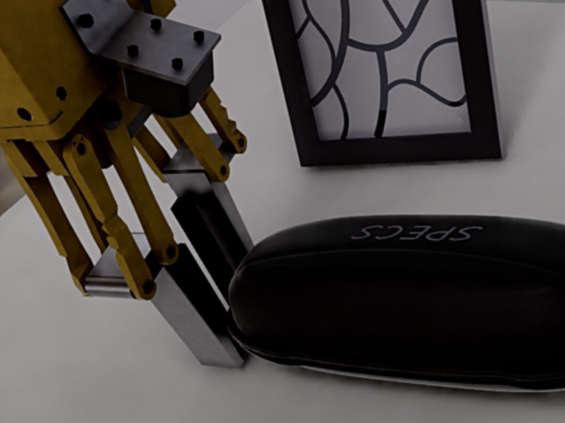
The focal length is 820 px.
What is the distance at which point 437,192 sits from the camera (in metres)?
0.413

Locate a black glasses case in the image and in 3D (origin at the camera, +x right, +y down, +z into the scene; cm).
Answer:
(303, 281), at (0.8, 2.7, 31.6)

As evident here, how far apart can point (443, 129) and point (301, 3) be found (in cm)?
9.7

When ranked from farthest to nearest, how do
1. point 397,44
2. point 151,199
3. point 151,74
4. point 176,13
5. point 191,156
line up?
point 176,13
point 397,44
point 191,156
point 151,199
point 151,74

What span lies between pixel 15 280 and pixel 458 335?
30.2 centimetres

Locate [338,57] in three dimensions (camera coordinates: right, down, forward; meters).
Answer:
(0.029, -0.080, 0.430)

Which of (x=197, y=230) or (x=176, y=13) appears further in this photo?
(x=176, y=13)

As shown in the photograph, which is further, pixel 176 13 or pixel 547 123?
pixel 176 13

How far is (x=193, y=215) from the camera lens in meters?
0.361

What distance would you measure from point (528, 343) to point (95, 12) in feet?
0.590

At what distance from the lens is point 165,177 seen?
357 millimetres

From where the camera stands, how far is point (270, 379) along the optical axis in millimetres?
359

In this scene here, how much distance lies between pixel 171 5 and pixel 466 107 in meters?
0.167

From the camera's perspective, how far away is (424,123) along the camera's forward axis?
424 mm

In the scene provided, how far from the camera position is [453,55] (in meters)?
0.402

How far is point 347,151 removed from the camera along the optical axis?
0.449 metres

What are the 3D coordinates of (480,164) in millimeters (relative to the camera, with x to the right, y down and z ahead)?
(101, -24, 417)

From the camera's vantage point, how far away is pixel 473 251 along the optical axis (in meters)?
0.291
